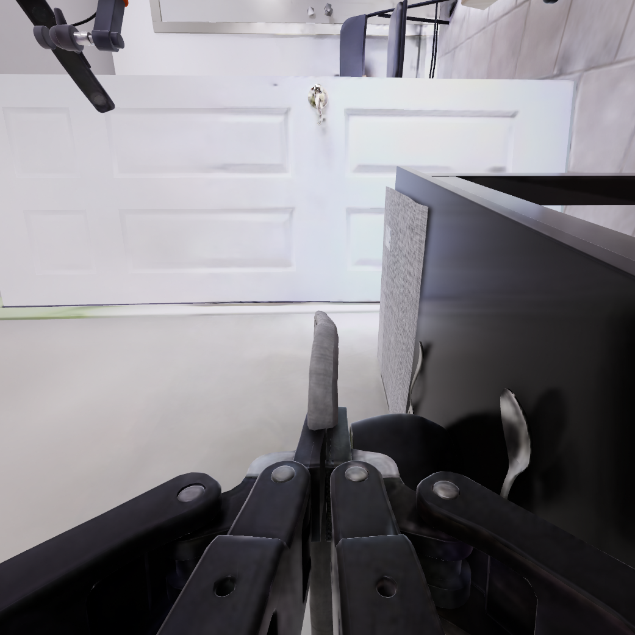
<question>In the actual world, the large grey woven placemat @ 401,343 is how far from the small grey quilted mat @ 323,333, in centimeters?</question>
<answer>It's about 48.6 cm.</answer>
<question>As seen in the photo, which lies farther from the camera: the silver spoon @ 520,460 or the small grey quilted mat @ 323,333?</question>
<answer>Probably the silver spoon.</answer>
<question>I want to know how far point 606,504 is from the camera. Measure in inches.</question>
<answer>That's 5.8 in.</answer>
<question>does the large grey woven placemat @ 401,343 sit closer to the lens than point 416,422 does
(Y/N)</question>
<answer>N</answer>
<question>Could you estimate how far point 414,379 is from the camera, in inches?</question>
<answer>Somewhere near 18.5 in.</answer>
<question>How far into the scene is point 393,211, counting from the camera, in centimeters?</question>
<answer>Approximately 61.1 cm.</answer>
